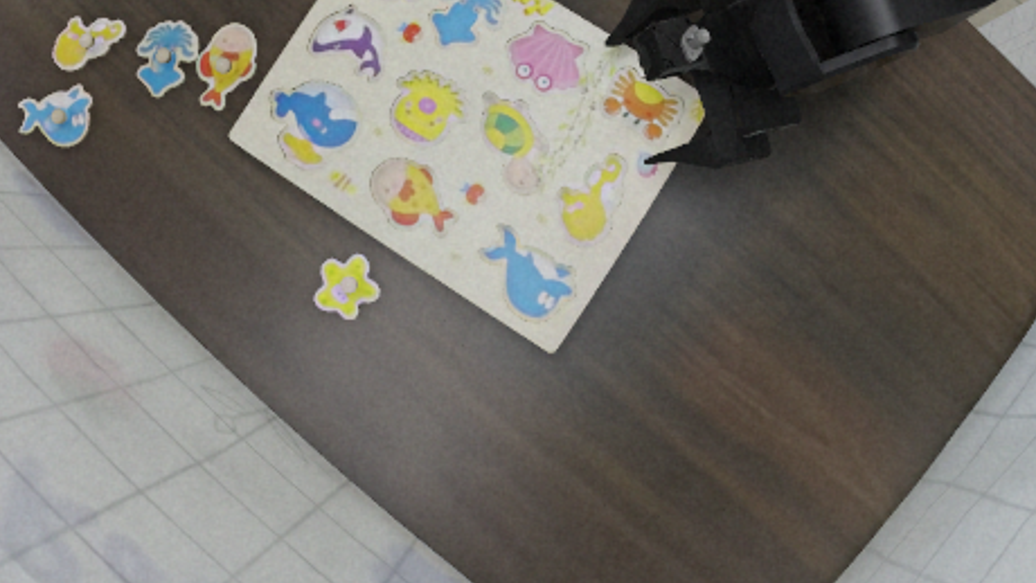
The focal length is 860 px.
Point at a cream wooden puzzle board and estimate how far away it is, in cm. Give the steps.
Position in the image: (523, 214)
Edge pixels: (308, 15), (634, 229)
Size in the image = √((634 - 308)² + (229 - 15)²) = 390 px
Real size ≈ 29.6 cm
Distance = focal length · real size / size in the image = 860 · 29.6 / 390 = 65.3 cm
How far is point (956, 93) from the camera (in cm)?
59.1
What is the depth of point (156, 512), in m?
0.43
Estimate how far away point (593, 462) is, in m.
0.61
